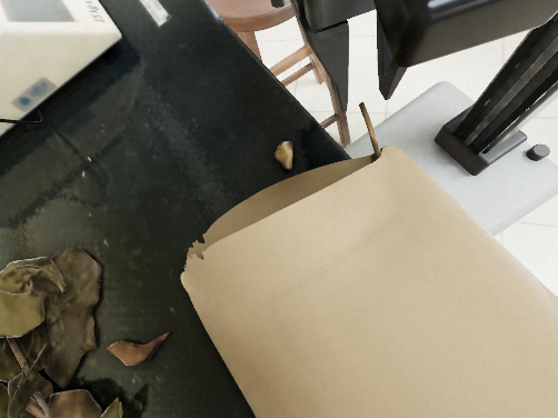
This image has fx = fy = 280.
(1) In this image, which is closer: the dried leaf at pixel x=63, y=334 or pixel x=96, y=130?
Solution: The dried leaf at pixel x=63, y=334 is nearer the lens.
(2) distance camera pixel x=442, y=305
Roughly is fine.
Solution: Its depth is about 5 in.
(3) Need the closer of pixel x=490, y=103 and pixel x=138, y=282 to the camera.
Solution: Pixel x=138, y=282 is the nearer one.
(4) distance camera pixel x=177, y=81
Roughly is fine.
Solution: 11 in or so.
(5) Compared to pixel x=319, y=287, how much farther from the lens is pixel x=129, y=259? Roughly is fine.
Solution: Pixel x=129, y=259 sits 3 in further back.
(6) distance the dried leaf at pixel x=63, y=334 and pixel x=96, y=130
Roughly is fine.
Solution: The distance is about 8 in.
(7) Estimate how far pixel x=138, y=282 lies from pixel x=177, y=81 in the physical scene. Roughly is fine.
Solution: Approximately 8 in.
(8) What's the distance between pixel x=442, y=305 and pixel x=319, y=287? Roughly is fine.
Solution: Roughly 2 in in a straight line.
